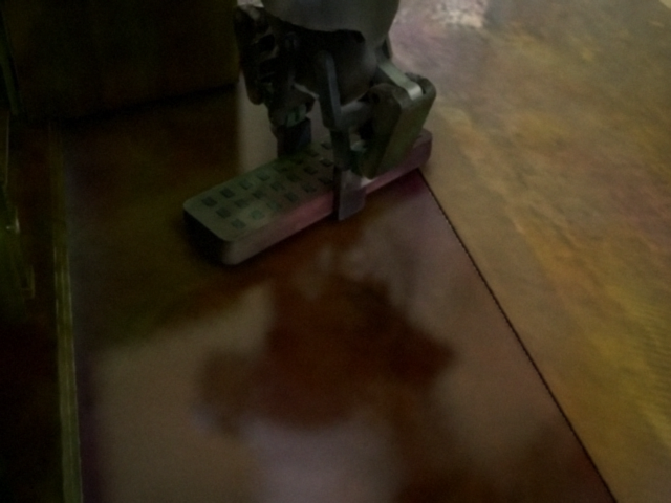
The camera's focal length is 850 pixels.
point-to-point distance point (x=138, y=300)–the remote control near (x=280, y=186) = 10.6 centimeters.
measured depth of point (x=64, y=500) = 34.6 centimeters.
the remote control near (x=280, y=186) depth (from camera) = 49.0 centimeters.
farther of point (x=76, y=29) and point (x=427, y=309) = Point (x=76, y=29).
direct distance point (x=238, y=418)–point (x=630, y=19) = 56.7 centimeters.
